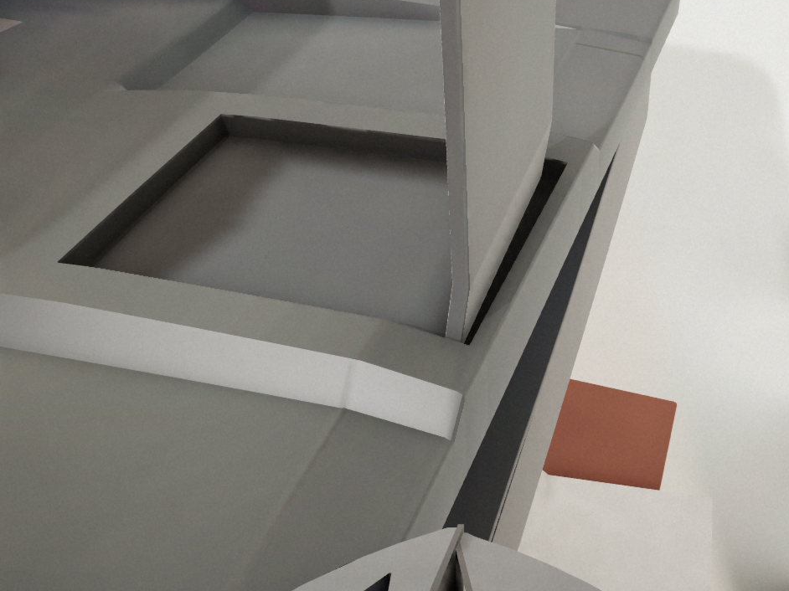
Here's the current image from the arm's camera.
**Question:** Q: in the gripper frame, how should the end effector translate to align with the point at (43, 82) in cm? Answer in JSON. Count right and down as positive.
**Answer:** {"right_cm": -13.1, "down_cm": -4.5}

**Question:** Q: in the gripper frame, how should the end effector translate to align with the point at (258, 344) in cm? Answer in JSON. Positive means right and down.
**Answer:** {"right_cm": -4.0, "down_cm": -0.3}

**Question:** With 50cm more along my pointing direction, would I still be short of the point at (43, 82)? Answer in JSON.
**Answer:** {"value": false}

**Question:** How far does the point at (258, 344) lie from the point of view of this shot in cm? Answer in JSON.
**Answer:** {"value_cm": 20.5}

